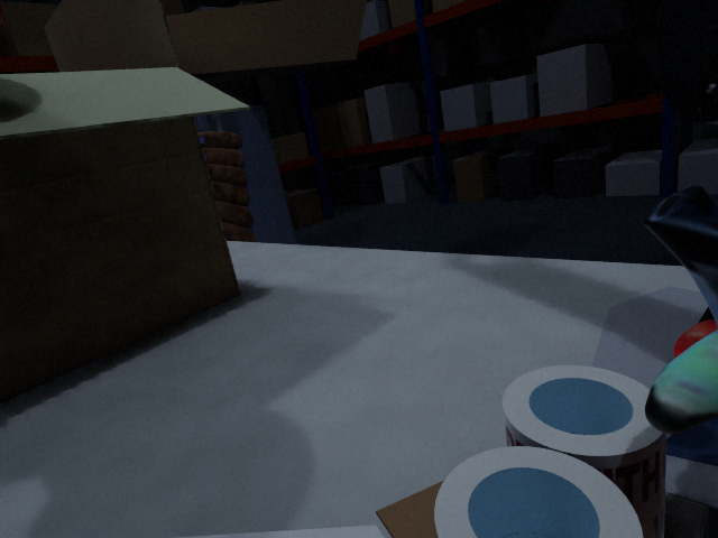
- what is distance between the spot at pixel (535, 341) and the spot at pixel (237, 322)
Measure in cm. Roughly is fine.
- 53 centimeters
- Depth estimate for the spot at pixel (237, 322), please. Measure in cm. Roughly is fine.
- 85 centimeters
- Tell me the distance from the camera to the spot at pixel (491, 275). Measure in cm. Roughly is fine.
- 83 centimeters
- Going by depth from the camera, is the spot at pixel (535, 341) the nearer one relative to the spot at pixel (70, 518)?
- no
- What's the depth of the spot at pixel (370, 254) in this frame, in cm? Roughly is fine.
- 112 centimeters
